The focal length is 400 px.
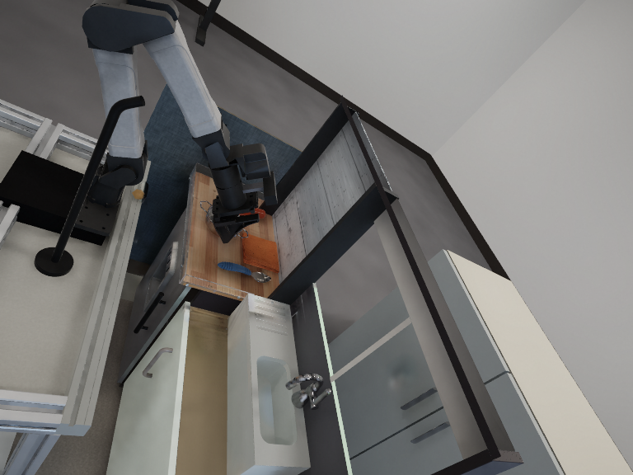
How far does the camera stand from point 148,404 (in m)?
0.85

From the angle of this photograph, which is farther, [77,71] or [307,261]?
[77,71]

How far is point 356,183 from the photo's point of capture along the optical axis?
85.9cm

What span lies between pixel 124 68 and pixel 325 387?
645 millimetres

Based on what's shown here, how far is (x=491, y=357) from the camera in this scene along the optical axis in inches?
41.67

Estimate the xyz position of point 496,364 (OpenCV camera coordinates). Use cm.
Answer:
(47.2, 33.2, 104.2)

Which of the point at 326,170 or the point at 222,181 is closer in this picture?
the point at 222,181

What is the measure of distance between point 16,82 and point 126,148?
1358 mm

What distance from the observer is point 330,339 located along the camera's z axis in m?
1.76

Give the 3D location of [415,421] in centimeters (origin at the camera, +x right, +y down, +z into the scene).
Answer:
(29.6, 55.0, 118.6)

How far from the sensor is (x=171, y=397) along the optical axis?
0.75 meters

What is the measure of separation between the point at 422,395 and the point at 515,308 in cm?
46.6

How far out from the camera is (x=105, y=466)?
3.183 ft

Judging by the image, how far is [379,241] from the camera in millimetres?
2715

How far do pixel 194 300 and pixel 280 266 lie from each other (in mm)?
235

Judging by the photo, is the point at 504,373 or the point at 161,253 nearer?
the point at 504,373

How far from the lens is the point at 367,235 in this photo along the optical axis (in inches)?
104.68
